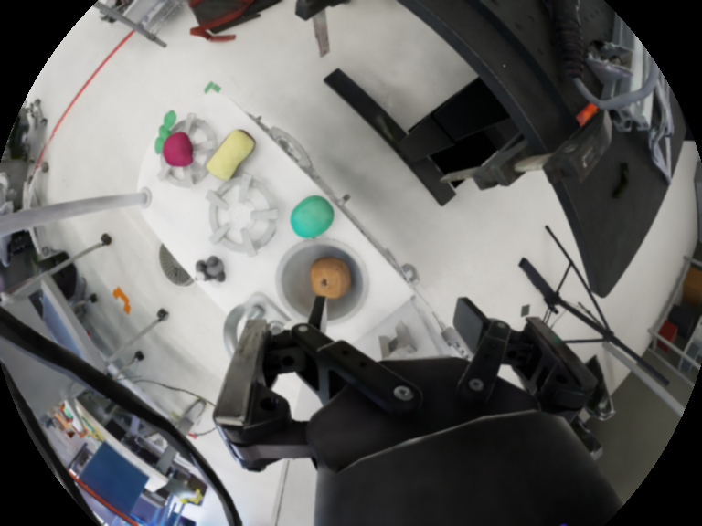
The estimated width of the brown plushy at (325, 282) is 7.3 cm.
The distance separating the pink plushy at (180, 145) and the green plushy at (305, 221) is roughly 24.9 cm.
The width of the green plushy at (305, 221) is 6.7 cm.
